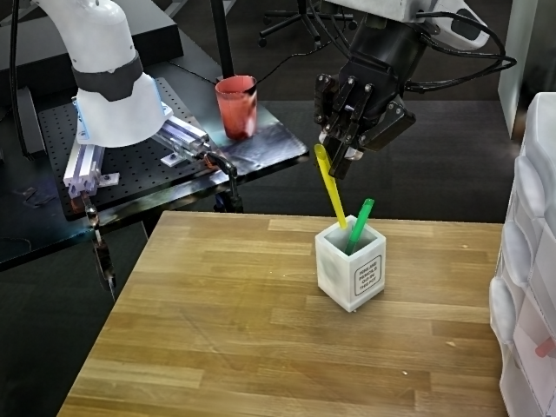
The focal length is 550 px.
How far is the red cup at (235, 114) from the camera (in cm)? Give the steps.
Actual size: about 12.9 cm
Opposite edges: (235, 76), (235, 139)
Size in the image = 139 - 76 = 63 px
Distance = focal length * actual size / size in the image = 550 * 12.9 / 63 = 112.6 cm
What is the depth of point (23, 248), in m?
0.91
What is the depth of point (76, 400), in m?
0.68
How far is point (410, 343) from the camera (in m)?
0.70
